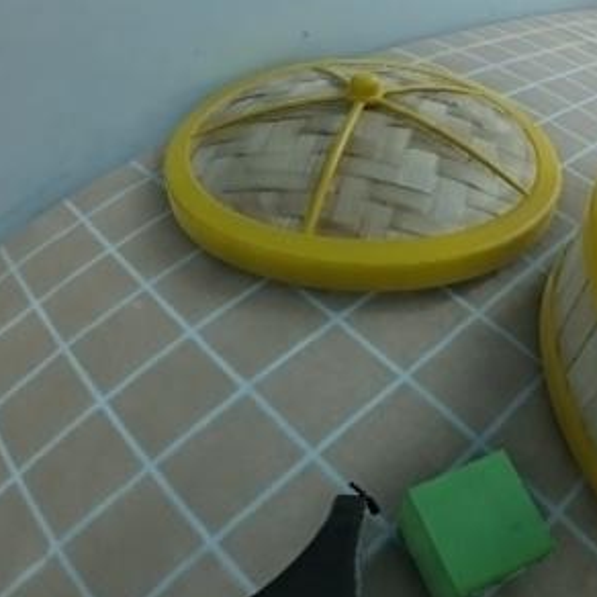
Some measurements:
Q1. Tell me how far into the scene the green cube @ (471, 522) sits, measured from the camera.
A1. approximately 12 cm

Q2. the depth at the surface at (121, 516)?
A2. approximately 17 cm

Q3. What's the camera depth reading for the surface at (121, 279)?
A3. approximately 24 cm

Q4. Range to the steamer lid @ (371, 164)?
A4. approximately 24 cm

Q5. Tell me how far into the scene the surface at (193, 39) sits, measured from the camera.
A5. approximately 30 cm

Q6. So how far away from us is the surface at (88, 256) in this picture?
A6. approximately 26 cm

